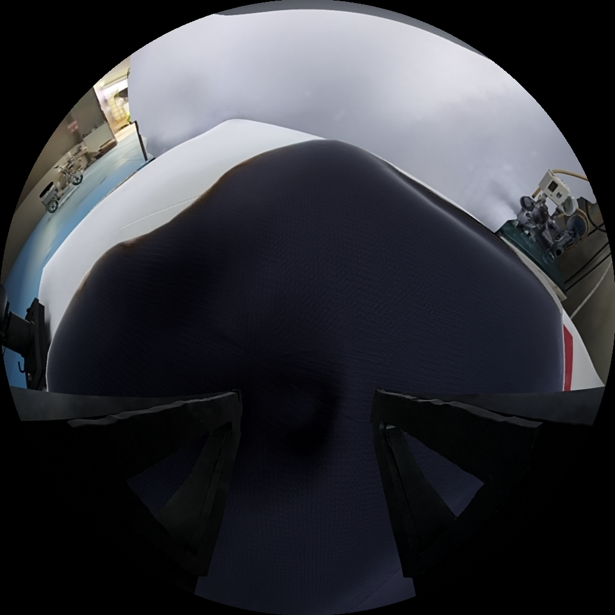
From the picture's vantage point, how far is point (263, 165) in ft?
0.673

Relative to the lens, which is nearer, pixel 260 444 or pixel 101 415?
pixel 101 415

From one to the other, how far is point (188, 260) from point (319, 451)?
0.459ft

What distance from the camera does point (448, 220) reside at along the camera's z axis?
153mm

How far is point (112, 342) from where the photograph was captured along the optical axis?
0.102 m

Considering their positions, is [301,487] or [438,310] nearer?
[301,487]

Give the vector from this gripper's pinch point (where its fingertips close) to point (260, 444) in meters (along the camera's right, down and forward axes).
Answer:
(-0.022, 0.027, 0.010)

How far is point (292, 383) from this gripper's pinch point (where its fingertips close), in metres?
0.024

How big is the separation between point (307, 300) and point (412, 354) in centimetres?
6.6

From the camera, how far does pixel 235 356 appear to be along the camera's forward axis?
10.3cm

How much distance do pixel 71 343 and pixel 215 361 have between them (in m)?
0.155

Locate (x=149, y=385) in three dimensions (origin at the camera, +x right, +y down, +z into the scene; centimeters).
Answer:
(-9.1, 4.5, 9.3)

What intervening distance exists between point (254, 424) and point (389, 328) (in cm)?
8.5

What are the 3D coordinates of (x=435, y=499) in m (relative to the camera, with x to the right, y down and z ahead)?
(0.036, 0.054, 0.034)

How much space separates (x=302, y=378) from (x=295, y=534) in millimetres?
89

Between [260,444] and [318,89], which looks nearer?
[260,444]

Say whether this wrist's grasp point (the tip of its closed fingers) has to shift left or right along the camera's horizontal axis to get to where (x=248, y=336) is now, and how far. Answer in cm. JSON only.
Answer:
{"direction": "left", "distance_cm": 3.0}

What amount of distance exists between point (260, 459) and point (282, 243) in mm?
124

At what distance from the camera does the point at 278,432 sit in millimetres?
86

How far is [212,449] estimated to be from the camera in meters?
0.053

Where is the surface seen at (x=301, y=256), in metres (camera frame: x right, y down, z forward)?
(-0.004, -0.031, 0.127)

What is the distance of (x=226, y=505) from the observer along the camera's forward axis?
68mm

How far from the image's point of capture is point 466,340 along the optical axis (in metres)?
0.108

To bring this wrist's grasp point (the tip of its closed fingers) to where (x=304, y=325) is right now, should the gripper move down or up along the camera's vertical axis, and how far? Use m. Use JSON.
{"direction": "up", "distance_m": 0.028}

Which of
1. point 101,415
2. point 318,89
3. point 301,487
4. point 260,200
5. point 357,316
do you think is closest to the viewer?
point 101,415

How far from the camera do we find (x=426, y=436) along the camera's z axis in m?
0.034

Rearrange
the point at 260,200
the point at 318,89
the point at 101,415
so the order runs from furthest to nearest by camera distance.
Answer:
the point at 318,89 > the point at 260,200 > the point at 101,415
